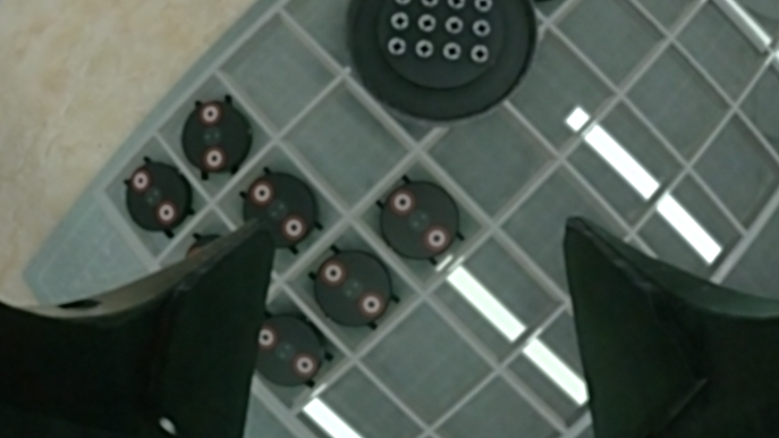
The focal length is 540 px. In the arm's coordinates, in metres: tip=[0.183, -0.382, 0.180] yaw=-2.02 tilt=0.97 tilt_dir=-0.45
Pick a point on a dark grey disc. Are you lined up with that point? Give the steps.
Dark grey disc: at (354, 293)
Spot straight below the gripper: (424, 219)
Offset right in the image ≈ -0.040 m
Offset up in the image ≈ -0.041 m
Image right, in the arm's axes = (cos(yaw), sin(yaw)) = (cos(-2.02), sin(-2.02)) = (-0.434, -0.901)
Image up, in the arm's axes = (-sin(yaw), cos(yaw)) = (0.901, -0.434)
Move = offset right × image right + offset up × image up = -0.040 × (-0.434, -0.901) + (-0.041) × (0.901, -0.434) = (-0.020, 0.054) m
Target = tip + move = (0.183, -0.382) + (-0.020, 0.054) = (0.163, -0.328) m
Length of the move = √((-0.020)² + 0.054²) = 0.058 m
Lined up (within 0.02 m)? 0.058 ≥ 0.02, so no
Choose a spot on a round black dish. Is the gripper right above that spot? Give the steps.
Round black dish: at (532, 27)
Spot straight below the gripper: (424, 219)
Offset right in the image ≈ 0.065 m
Offset up in the image ≈ 0.106 m
Image right, in the arm's axes = (cos(yaw), sin(yaw)) = (cos(-2.02), sin(-2.02)) = (-0.434, -0.901)
Image up, in the arm's axes = (-sin(yaw), cos(yaw)) = (0.901, -0.434)
Move = offset right × image right + offset up × image up = 0.065 × (-0.434, -0.901) + 0.106 × (0.901, -0.434) = (0.067, -0.105) m
Target = tip + move = (0.183, -0.382) + (0.067, -0.105) = (0.250, -0.487) m
Length of the move = √(0.067² + (-0.105)²) = 0.125 m
Lined up (within 0.02 m)? 0.125 ≥ 0.02, so no
